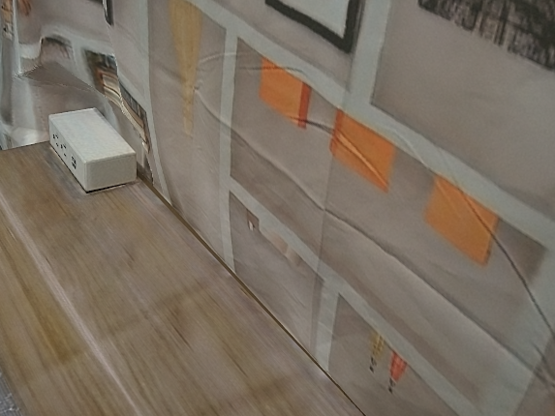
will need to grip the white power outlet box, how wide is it Side to side, the width of the white power outlet box is about 8.1 cm.
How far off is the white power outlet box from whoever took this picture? From where the picture was taken, the white power outlet box is about 97.3 cm away.
